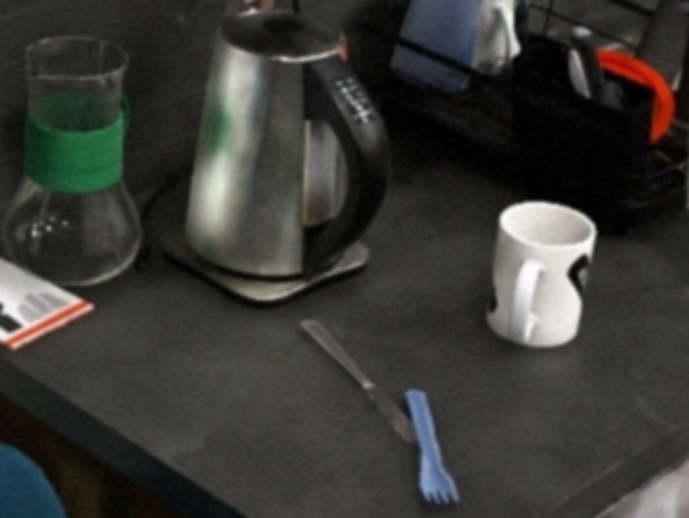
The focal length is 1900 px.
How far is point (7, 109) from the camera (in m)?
1.769
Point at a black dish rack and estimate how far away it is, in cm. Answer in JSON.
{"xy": [382, 33], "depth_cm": 204.8}
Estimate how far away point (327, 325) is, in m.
1.743
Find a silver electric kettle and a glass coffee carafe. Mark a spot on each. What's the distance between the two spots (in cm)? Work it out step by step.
Silver electric kettle: pixel (257, 92), depth ~ 169.7 cm
Glass coffee carafe: pixel (96, 231), depth ~ 174.4 cm
Difference across the image ~ 19.2 cm
Depth difference = 174.4 - 169.7 = 4.7 cm
Straight-line distance = sqrt(difference across the image**2 + depth difference**2) = sqrt(19.2**2 + 4.7**2) = 19.8 cm
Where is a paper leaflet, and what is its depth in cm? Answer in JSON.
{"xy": [25, 300], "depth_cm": 174.0}
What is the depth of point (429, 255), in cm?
187.1
